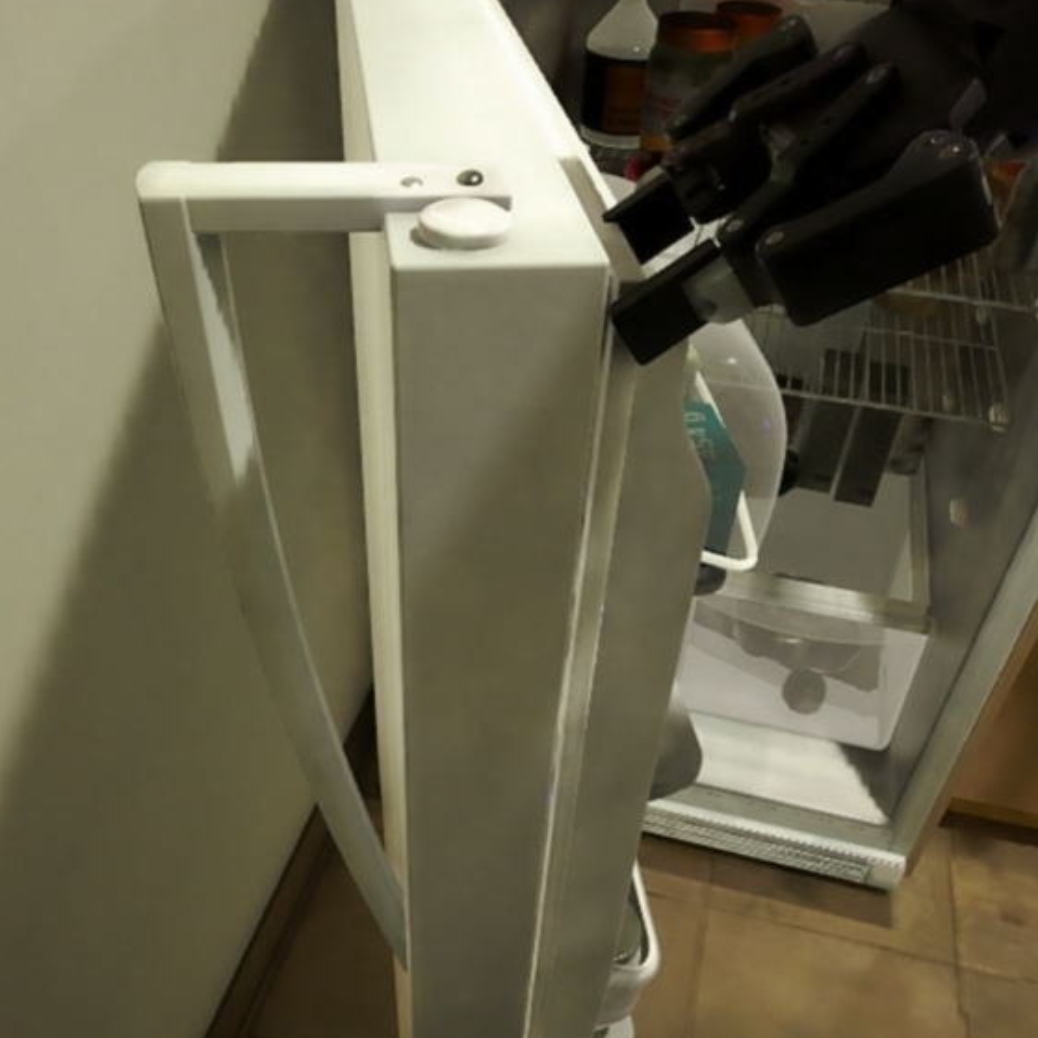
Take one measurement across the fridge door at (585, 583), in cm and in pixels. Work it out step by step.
Real size: about 24.2 cm
Opposite edges: (261, 666), (763, 539)
Size in pixels = sqrt((763 - 261)^2 + (666 - 539)^2) = 518 px
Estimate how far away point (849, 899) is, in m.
1.528
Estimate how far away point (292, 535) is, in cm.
121.1
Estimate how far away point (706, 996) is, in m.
1.411
